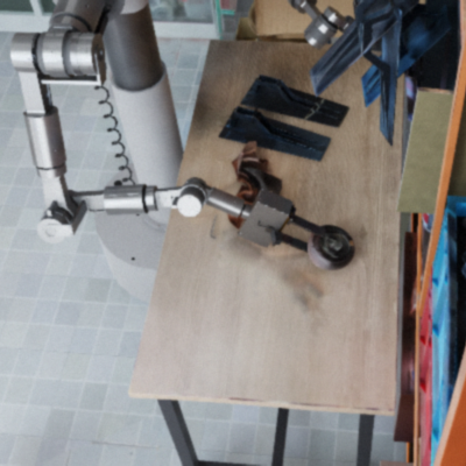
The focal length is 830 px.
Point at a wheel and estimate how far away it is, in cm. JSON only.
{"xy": [326, 253], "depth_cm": 203.1}
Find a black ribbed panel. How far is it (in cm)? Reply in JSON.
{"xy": [256, 96], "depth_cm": 242.1}
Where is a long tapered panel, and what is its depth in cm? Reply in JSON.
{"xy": [388, 104], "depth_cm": 176.8}
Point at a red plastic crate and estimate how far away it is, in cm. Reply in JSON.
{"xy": [425, 375], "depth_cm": 182.3}
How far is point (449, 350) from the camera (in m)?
1.363
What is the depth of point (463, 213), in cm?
157.7
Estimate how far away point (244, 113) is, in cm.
231.3
